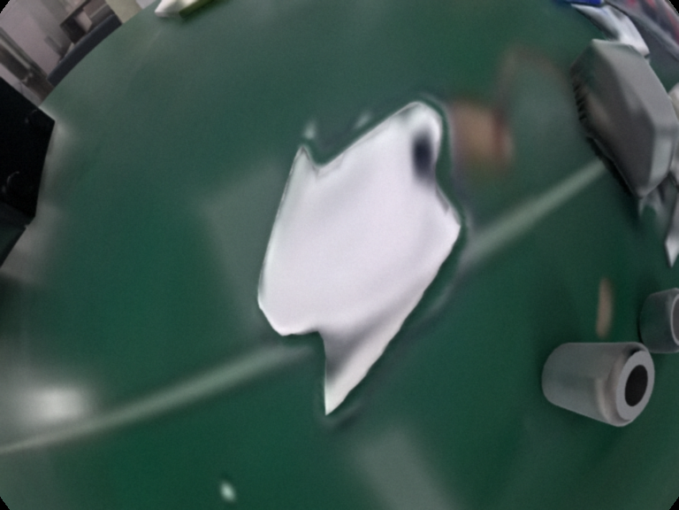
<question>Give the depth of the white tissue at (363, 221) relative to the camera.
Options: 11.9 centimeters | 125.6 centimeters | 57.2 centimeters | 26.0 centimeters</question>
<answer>11.9 centimeters</answer>
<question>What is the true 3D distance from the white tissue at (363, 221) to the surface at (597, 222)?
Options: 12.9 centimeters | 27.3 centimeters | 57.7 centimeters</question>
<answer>12.9 centimeters</answer>
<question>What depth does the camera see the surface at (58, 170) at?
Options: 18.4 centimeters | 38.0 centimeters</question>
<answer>18.4 centimeters</answer>
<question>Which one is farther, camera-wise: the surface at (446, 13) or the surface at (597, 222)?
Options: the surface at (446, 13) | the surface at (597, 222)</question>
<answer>the surface at (446, 13)</answer>
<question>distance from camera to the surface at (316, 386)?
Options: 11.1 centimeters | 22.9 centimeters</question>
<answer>11.1 centimeters</answer>
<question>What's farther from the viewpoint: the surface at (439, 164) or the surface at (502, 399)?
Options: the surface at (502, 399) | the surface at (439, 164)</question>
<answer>the surface at (439, 164)</answer>
